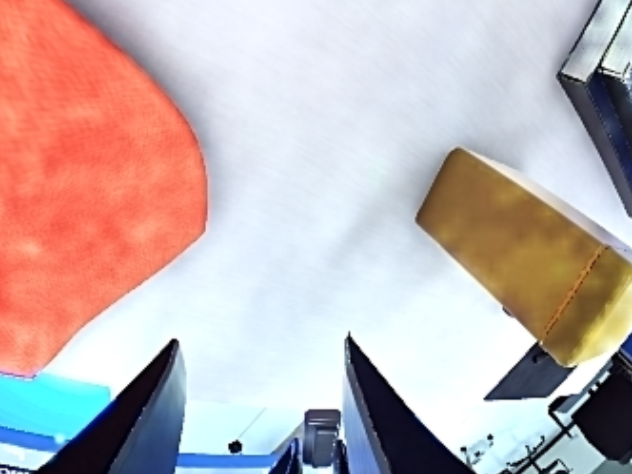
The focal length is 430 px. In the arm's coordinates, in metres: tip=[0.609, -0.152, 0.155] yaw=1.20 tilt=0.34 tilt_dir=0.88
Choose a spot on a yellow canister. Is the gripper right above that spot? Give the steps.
Yellow canister: at (520, 248)
Where the gripper would land: (201, 199)
Error right in the picture ≈ 0.138 m
Error up in the picture ≈ -0.034 m
Picture right, in the arm's axes = (cos(yaw), sin(yaw)) = (cos(1.20), sin(1.20)) = (0.362, 0.932)
Picture up, in the arm's axes = (-sin(yaw), cos(yaw)) = (-0.932, 0.362)
Move = error right × picture right + error up × picture up = 0.138 × (0.362, 0.932) + (-0.034) × (-0.932, 0.362) = (0.082, 0.116) m
New position = tip + move = (0.609, -0.152) + (0.082, 0.116) = (0.691, -0.036) m
Length of the move = √(0.082² + 0.116²) = 0.142 m
Lined up (within 0.02 m)? 0.142 ≥ 0.02, so no
